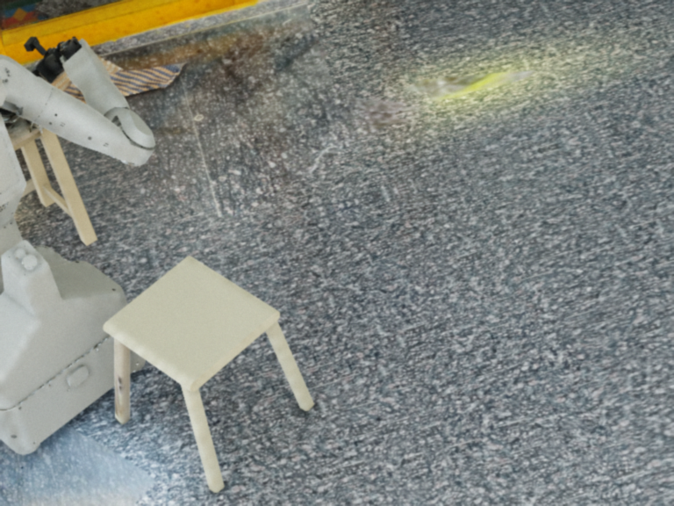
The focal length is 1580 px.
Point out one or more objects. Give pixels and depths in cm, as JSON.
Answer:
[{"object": "stool", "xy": [183, 322], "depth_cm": 431.5}]

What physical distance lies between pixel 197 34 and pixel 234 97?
43.1 centimetres

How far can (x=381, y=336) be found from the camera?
4.761 metres

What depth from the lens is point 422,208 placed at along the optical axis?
513.1 cm

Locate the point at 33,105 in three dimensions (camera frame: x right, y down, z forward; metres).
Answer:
(-0.819, -0.397, 4.258)

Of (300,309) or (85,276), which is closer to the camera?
(85,276)

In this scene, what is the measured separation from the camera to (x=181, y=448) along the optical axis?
179.66 inches

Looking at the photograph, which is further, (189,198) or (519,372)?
(189,198)

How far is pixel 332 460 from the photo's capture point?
14.619 ft

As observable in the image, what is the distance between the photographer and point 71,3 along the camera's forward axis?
6.133 m

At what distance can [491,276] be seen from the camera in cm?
487.6

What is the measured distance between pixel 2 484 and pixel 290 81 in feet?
6.222

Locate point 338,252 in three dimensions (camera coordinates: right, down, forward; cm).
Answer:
(0.4, -0.1, 504.2)

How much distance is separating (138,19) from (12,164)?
1.910m

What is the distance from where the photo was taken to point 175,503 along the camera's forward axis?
4426mm

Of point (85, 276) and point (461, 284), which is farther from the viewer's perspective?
point (461, 284)

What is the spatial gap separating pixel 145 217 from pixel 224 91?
2.191 feet

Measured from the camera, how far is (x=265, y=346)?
4799mm
